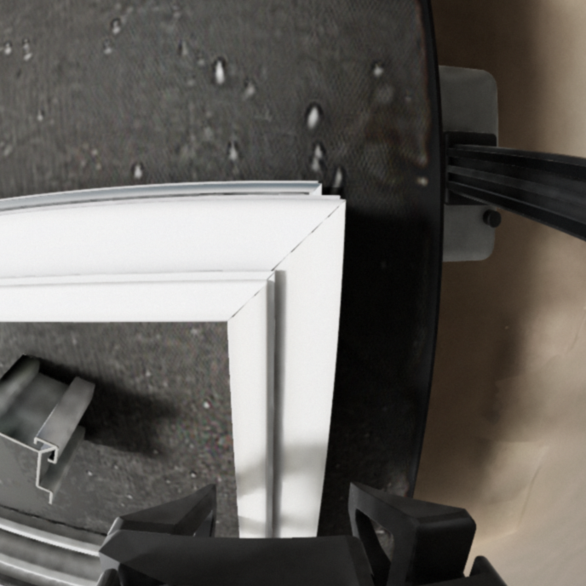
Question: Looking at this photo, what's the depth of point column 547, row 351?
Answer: 132.2 cm

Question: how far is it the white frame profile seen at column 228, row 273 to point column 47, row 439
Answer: 12.5 cm

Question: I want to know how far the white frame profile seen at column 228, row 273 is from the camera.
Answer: 13.0 cm

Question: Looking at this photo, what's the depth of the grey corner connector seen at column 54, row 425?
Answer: 17.5 cm

